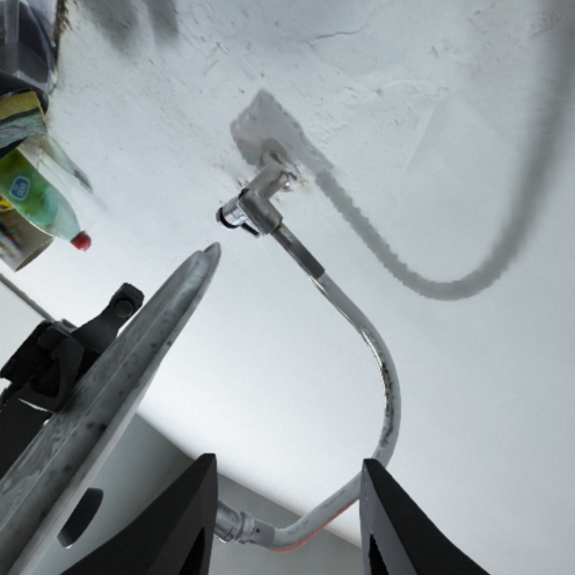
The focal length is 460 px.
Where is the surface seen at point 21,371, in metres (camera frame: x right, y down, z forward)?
(-0.254, 0.080, 0.443)

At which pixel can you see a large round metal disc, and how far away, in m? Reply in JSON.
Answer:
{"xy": [17, 528], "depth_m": 0.118}

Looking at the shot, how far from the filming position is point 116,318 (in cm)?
47.4

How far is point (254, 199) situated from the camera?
0.413 m

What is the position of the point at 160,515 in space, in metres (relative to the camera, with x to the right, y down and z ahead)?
(-0.020, 0.036, 0.074)

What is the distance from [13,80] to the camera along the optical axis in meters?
0.493

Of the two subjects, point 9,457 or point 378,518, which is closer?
point 378,518

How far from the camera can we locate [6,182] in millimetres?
715

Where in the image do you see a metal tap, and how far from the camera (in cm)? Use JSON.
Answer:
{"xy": [267, 223], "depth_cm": 42.0}

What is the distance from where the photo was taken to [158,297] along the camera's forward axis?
345 mm

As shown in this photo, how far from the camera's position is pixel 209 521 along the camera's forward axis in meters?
0.097

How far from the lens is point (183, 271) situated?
0.298m

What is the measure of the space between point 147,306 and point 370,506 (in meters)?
0.296

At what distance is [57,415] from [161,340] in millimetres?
280

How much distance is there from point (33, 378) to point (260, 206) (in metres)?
0.259

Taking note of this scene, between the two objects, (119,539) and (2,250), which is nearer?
(119,539)

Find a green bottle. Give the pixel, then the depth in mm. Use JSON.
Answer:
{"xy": [26, 179], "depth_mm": 723}

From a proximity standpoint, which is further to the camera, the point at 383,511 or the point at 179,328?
the point at 179,328

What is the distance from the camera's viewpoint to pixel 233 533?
34.1 centimetres

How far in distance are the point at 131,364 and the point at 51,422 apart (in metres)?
0.286
